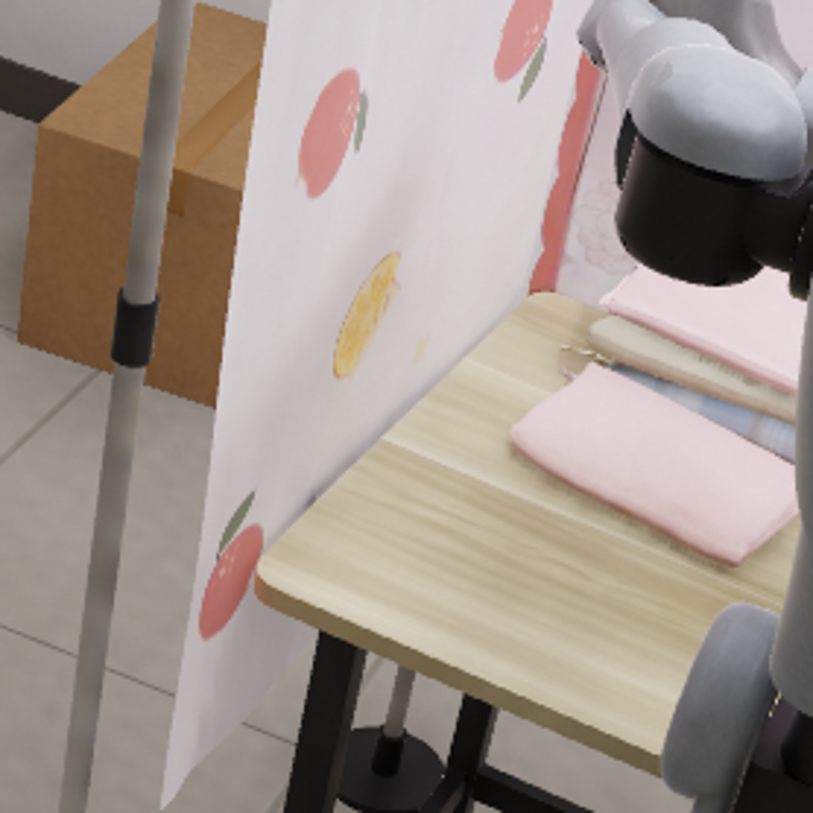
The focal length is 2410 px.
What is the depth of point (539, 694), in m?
1.887
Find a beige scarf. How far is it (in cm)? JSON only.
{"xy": [679, 369], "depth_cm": 221.2}
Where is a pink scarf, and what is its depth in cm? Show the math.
Position in the image: (709, 498)
Endpoints: (541, 403), (783, 527)
Span in pixels = √((783 - 541)² + (527 - 403)²) = 272 px
True span ≈ 24.6 cm
Depth = focal length × true span / span in pixels = 2410 × 24.6 / 272 = 218.0 cm
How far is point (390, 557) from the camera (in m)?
1.992
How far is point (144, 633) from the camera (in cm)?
302.0
